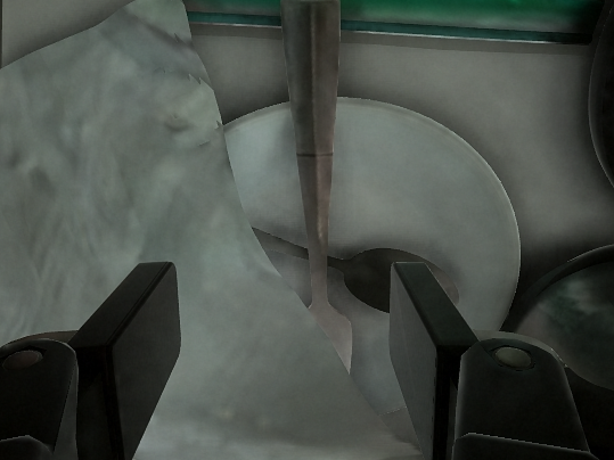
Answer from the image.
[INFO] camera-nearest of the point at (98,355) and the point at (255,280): the point at (98,355)
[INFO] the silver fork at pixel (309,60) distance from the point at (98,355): 14 centimeters
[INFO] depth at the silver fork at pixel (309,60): 19 centimeters
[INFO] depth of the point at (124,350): 8 centimeters
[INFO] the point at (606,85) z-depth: 20 centimeters
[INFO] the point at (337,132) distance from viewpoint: 21 centimeters
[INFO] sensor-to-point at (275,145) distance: 21 centimeters
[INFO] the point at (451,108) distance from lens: 22 centimeters
